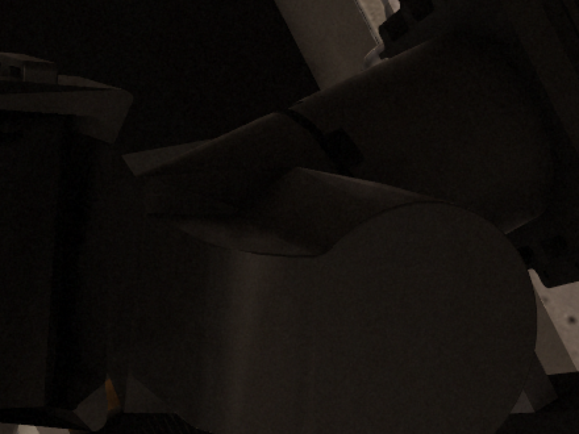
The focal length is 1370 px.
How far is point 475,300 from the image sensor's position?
0.271 m

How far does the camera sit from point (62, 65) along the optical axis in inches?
27.58

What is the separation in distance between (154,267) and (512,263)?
0.237 ft

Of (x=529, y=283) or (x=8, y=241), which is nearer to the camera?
(x=529, y=283)

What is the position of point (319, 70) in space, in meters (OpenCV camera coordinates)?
(0.025, -0.125, 1.169)

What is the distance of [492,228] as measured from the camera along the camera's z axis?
0.884ft

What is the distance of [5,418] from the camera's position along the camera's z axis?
318 mm

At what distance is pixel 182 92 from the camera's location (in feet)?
2.771

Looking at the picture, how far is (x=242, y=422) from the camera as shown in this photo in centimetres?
25.5

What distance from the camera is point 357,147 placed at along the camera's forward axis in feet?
1.098

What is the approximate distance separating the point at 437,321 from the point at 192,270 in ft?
0.160

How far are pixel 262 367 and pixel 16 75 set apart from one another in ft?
0.337

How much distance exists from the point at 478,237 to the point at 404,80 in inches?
3.49

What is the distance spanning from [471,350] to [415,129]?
8.2 cm

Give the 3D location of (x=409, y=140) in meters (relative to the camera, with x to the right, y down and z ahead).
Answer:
(0.030, -0.019, 0.337)

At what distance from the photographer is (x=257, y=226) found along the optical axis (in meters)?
0.280

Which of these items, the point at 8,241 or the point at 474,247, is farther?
the point at 8,241

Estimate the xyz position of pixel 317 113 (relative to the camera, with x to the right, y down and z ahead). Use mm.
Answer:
(7, -26, 342)

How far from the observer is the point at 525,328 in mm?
277
